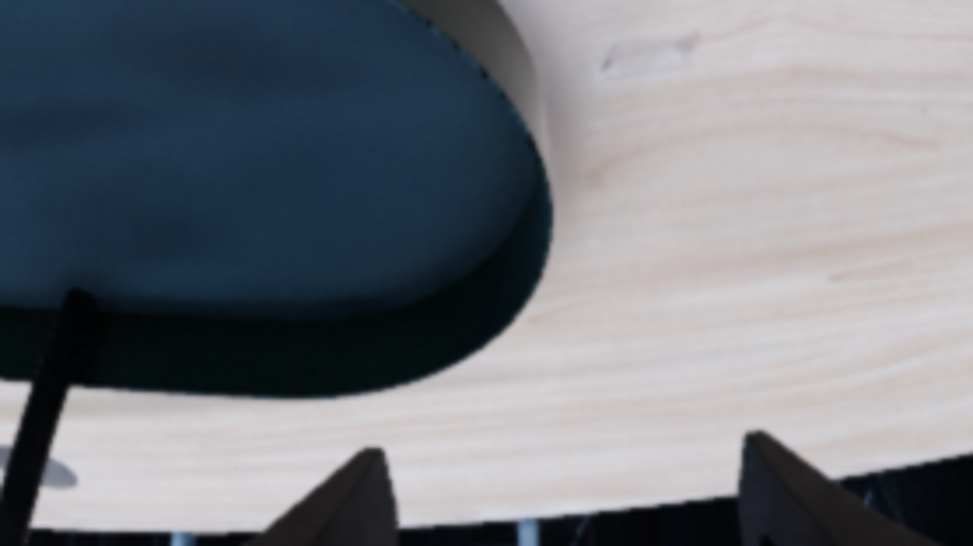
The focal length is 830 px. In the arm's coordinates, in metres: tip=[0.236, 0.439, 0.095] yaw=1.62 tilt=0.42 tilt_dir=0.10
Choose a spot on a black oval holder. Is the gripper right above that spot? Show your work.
Black oval holder: pixel (201, 141)
Going straight down, the gripper lands at: (539, 35)
Offset right in the image ≈ -0.088 m
Offset up in the image ≈ -0.022 m
Image right, in the arm's axes = (cos(yaw), sin(yaw)) = (cos(1.62), sin(1.62)) = (-0.049, 0.999)
Image up, in the arm's axes = (-sin(yaw), cos(yaw)) = (-0.999, -0.049)
Move = offset right × image right + offset up × image up = -0.088 × (-0.049, 0.999) + (-0.022) × (-0.999, -0.049) = (0.026, -0.087) m
Goal = tip + move = (0.236, 0.439) + (0.026, -0.087) = (0.262, 0.352) m
Length of the move = √(0.026² + (-0.087)²) = 0.091 m
Lined up (within 0.02 m)? 0.091 ≥ 0.02, so no
